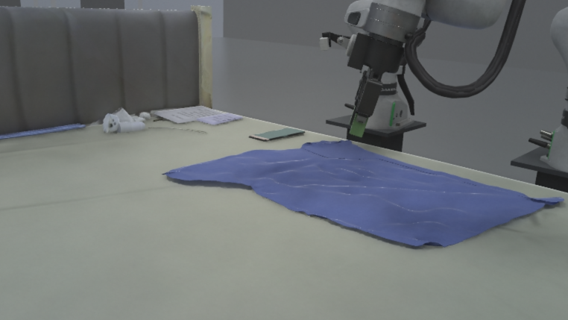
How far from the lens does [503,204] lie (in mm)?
1062

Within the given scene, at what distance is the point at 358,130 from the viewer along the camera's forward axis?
922 millimetres

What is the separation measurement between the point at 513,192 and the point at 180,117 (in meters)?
1.051

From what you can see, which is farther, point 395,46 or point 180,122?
point 180,122

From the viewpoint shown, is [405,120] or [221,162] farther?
[405,120]

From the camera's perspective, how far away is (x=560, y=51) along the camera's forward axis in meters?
1.263

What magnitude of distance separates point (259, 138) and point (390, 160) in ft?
1.284

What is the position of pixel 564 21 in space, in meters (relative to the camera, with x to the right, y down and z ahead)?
(0.668, -0.330, 1.241)

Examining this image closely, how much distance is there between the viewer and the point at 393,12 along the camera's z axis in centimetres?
85.9

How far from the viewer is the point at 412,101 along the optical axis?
1.717m

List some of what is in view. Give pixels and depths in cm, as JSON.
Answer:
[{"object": "smartphone", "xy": [270, 137], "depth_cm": 152.3}, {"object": "blue cloth", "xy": [416, 216], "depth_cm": 98.3}, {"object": "small leaflet", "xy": [214, 119], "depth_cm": 172.7}, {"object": "white paper card", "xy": [177, 116], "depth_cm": 173.0}, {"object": "white hand controller", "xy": [111, 127], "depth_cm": 152.5}]

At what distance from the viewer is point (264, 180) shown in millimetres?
1137

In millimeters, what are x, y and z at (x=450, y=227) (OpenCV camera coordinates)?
(301, 121, 942)

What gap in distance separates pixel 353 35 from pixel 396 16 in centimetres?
8.5

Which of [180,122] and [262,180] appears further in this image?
[180,122]

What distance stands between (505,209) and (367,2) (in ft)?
2.718

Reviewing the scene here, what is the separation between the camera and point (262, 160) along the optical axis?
51.23 inches

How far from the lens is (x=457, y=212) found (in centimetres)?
99.5
